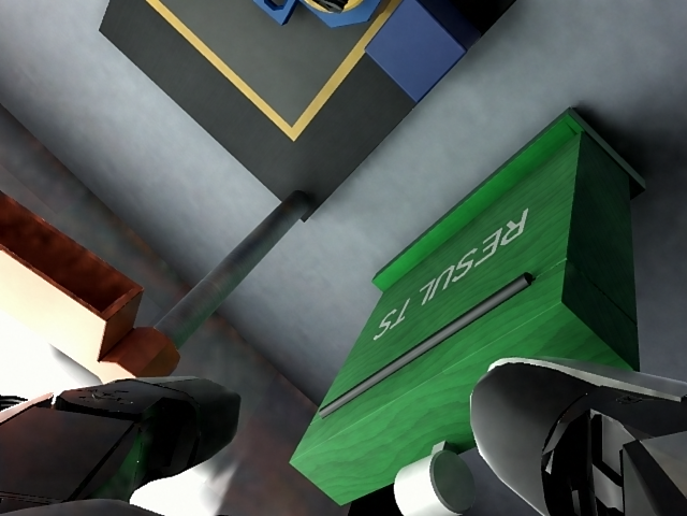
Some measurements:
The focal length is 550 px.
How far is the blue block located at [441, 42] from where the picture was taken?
Looks like 203 millimetres.

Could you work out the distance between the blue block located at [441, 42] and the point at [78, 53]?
222 millimetres or so.

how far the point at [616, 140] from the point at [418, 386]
About 143 millimetres, straight-line.

